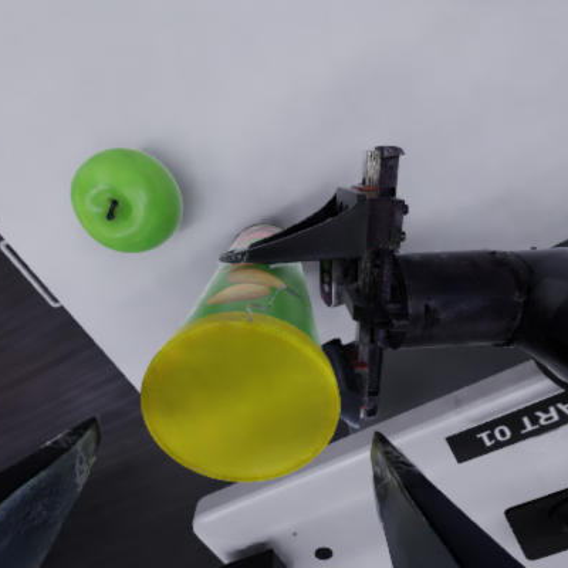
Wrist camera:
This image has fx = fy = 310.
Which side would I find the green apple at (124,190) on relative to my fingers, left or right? left
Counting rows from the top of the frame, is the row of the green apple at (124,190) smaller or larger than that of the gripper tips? smaller
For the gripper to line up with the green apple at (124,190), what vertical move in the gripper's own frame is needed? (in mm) 73 up
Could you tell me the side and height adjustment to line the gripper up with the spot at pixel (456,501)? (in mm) 183 to the right / 210 down
